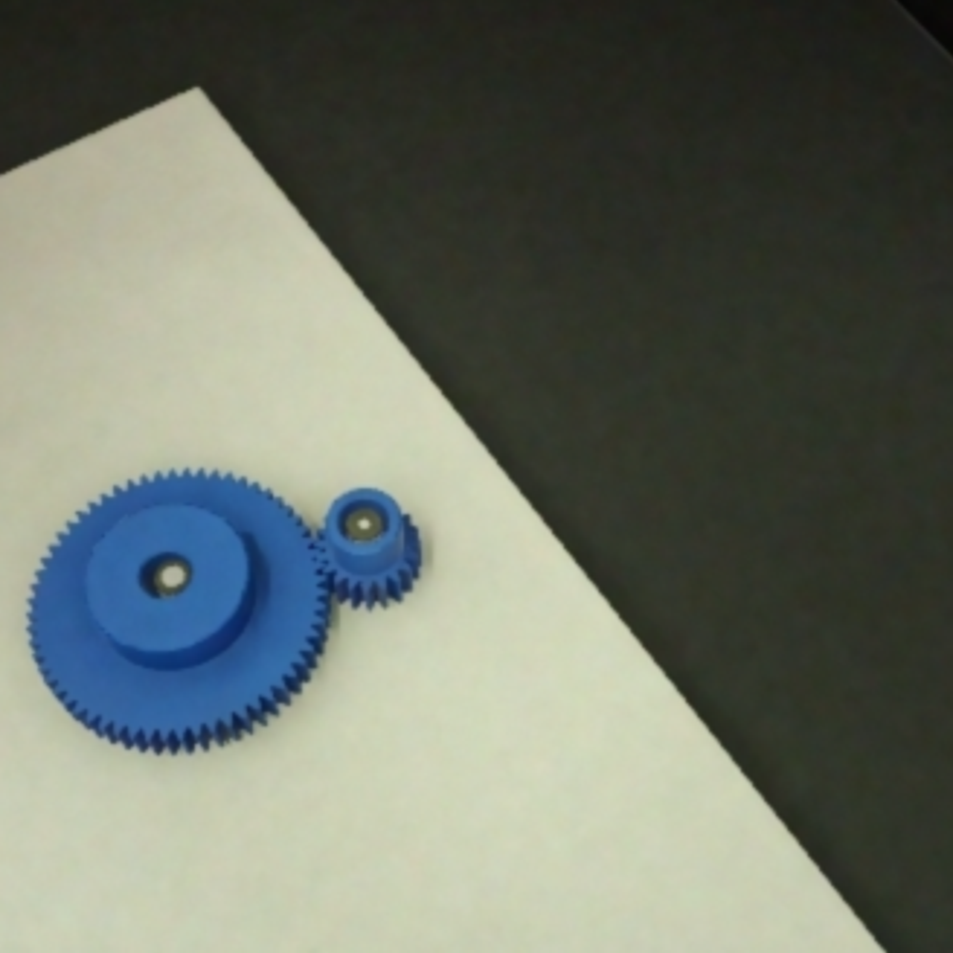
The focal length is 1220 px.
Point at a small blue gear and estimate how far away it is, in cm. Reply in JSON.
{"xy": [364, 562], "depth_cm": 24.7}
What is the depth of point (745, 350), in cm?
29.8
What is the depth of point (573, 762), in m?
0.244
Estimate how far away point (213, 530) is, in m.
0.248
